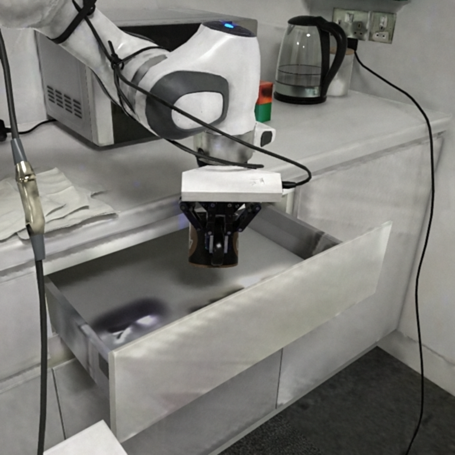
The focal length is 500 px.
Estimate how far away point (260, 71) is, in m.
1.674
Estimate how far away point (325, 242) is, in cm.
104.7
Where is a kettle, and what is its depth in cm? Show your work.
Location: (309, 68)
Edge pixels: (279, 49), (341, 65)
Size in the image = sqrt((341 - 279)**2 + (65 - 49)**2) = 64 px
Real size ~ 18.9 cm
Depth = focal length * real size / size in the image = 500 * 18.9 / 64 = 147.7 cm
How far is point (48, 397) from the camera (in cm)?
89.1
